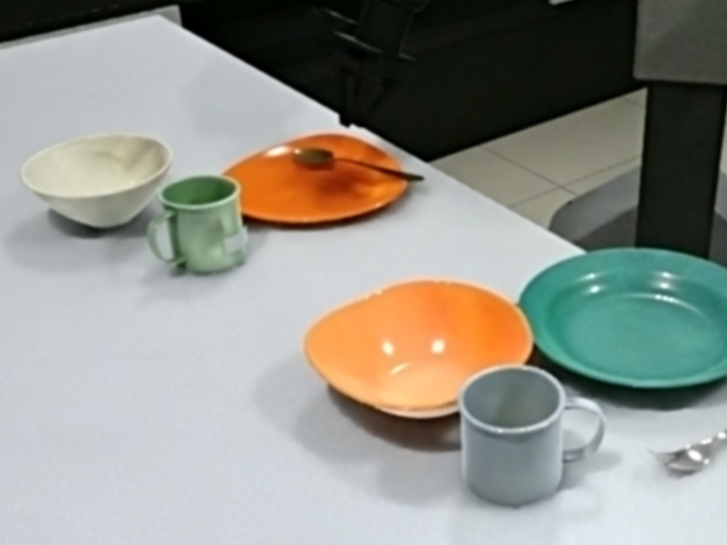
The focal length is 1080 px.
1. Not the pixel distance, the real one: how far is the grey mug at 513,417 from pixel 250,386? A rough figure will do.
Around 27 cm
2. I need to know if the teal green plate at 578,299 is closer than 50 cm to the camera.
Nope
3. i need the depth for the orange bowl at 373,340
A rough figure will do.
Around 104 cm
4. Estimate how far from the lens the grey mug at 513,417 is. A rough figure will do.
Around 92 cm
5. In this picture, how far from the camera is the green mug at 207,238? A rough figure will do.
Around 121 cm
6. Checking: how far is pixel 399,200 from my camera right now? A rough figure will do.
Around 135 cm
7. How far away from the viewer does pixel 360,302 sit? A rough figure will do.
Around 105 cm
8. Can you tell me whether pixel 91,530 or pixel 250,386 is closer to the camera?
Pixel 91,530
